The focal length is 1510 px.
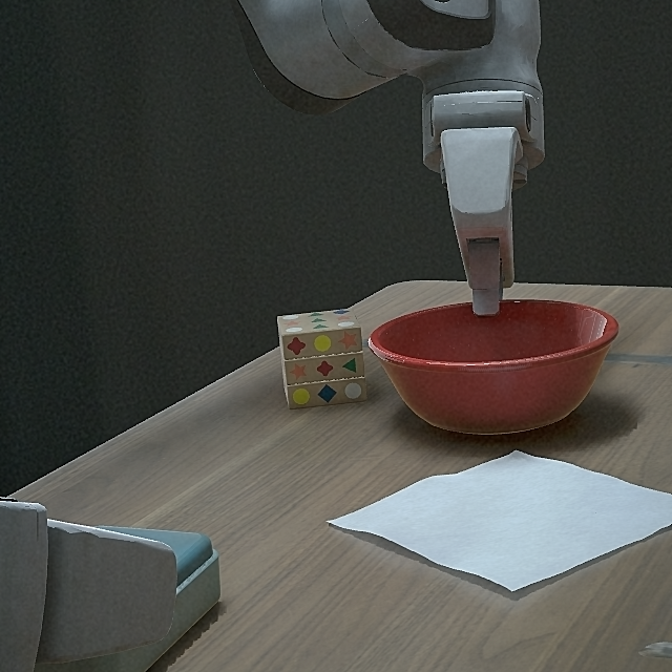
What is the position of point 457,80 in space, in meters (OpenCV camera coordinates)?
(0.086, -0.181, 1.071)

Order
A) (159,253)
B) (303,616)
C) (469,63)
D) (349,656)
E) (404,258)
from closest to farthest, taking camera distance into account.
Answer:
1. (349,656)
2. (303,616)
3. (469,63)
4. (404,258)
5. (159,253)

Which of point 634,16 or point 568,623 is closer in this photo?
point 568,623

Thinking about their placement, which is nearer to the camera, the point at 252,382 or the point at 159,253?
the point at 252,382

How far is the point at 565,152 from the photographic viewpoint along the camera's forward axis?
2492 millimetres

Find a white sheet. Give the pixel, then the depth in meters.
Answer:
(509,518), 0.836 meters

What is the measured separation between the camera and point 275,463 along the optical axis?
964mm

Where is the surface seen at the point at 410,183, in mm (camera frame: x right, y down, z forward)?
(129, -267, 2638)

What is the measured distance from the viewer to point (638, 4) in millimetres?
2378

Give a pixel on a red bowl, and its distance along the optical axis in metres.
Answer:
[500,368], 0.928 metres

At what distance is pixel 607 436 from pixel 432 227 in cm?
170.5

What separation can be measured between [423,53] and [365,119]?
1625 mm

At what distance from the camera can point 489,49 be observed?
106.9 cm

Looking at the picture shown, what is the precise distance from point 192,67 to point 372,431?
1.89m

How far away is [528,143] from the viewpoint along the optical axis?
1068 mm

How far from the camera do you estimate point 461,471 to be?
3.005 ft

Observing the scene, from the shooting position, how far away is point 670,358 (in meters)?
1.11

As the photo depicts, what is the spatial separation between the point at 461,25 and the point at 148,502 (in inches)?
15.33

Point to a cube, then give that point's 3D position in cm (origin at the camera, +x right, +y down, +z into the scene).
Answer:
[329,364], at (-0.5, 2.0, 106.3)

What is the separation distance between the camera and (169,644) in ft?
2.34
